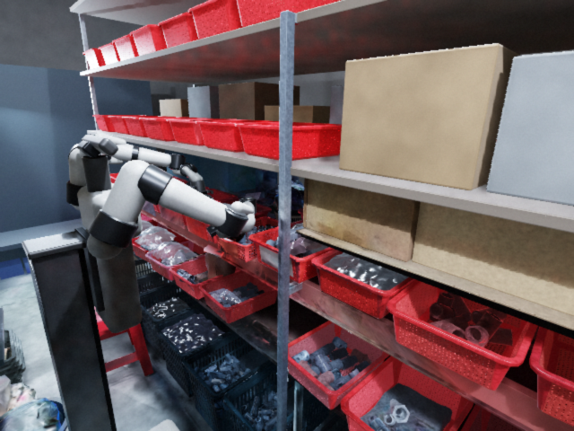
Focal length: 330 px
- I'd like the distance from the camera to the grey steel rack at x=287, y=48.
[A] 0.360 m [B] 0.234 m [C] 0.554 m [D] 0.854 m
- [D] 0.854 m
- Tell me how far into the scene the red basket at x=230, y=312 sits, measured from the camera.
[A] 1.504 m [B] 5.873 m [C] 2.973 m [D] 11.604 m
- [A] 1.504 m
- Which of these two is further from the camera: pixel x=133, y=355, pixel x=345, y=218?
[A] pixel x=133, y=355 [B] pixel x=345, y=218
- [A] pixel x=133, y=355
